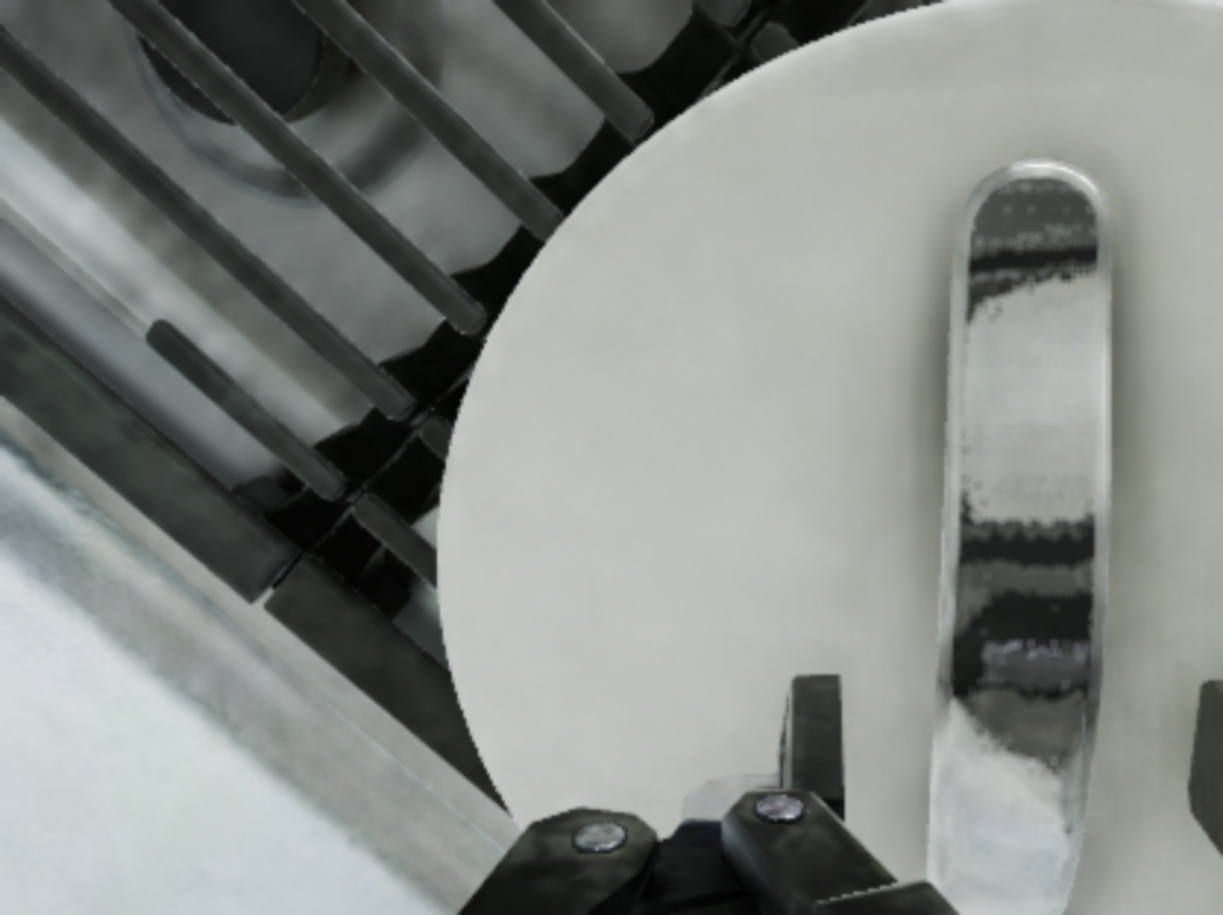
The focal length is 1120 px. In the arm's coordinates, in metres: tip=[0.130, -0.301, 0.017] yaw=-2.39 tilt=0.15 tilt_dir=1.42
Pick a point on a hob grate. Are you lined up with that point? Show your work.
Hob grate: pixel (247, 532)
Going straight down, the gripper lands at: (1004, 659)
Error right in the image ≈ -0.216 m
Error up in the image ≈ -0.036 m, ignoring height (the point only appears above the landing spot because of the viewpoint)
Image right, in the arm's axes = (cos(yaw), sin(yaw)) = (cos(-2.39), sin(-2.39)) = (-0.731, -0.683)
Image up, in the arm's axes = (-sin(yaw), cos(yaw)) = (0.683, -0.731)
Move = error right × image right + error up × image up = -0.216 × (-0.731, -0.683) + (-0.036) × (0.683, -0.731) = (0.133, 0.174) m
Target = tip + move = (0.130, -0.301) + (0.133, 0.174) = (0.263, -0.127) m
Distance to move = √(0.133² + 0.174²) = 0.219 m
Lined up (within 0.02 m)? 0.219 ≥ 0.02, so no
